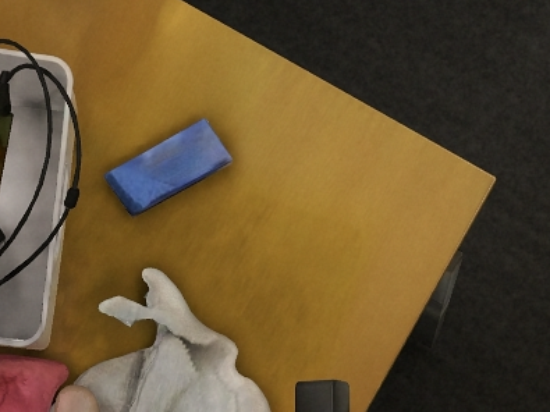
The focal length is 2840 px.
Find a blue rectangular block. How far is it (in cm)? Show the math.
Pixel: (148, 169)
Edges: (117, 197), (219, 140)
Span in the image = √((219 − 117)² + (197 − 140)²) = 117 px
Physical span ≈ 11.8 cm
Distance from the camera = focal length × physical span ÷ span in the image = 2840 × 11.8 ÷ 117 = 286.4 cm
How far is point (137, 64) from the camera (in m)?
2.90
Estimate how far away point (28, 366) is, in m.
2.80
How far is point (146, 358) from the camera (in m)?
2.82
